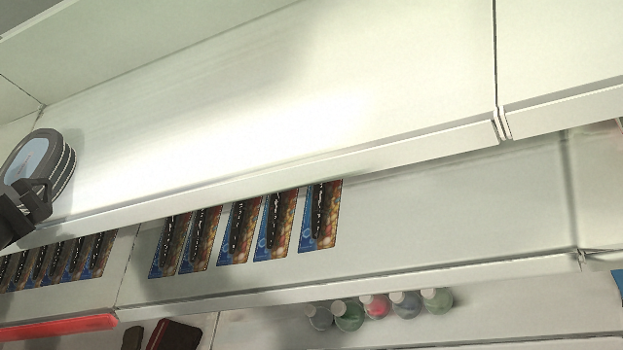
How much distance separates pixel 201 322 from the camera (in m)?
1.533

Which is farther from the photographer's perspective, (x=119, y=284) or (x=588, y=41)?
(x=119, y=284)

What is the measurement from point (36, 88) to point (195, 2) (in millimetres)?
432

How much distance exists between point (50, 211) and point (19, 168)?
0.482 feet

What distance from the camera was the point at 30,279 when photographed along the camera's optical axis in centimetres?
149.3

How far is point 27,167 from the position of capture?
3.235 ft

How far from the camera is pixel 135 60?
42.08 inches

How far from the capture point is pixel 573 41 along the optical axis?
23.04 inches

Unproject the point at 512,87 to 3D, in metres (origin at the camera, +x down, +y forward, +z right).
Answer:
(-0.083, 0.596, 0.191)

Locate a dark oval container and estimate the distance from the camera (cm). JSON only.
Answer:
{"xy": [60, 179], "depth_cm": 98.2}

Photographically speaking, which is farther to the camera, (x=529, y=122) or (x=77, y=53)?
(x=77, y=53)

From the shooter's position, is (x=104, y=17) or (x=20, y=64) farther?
(x=20, y=64)

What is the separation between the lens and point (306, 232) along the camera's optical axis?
1.070m

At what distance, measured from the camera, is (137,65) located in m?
1.079

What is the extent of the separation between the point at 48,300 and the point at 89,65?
60.1 cm

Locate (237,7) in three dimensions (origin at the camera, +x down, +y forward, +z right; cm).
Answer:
(-25.0, 93.3, -11.1)

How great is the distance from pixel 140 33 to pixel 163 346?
839mm

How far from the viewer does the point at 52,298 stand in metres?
1.401
